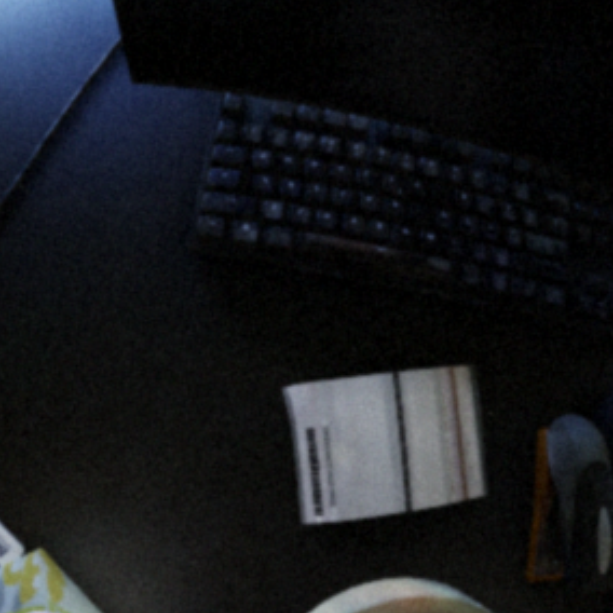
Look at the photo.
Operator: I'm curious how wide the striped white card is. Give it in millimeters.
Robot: approx. 101 millimetres
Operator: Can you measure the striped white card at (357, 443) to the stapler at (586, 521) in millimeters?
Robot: approx. 170 millimetres
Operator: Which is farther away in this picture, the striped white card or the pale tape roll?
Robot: the striped white card
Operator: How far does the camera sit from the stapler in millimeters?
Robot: approx. 288 millimetres
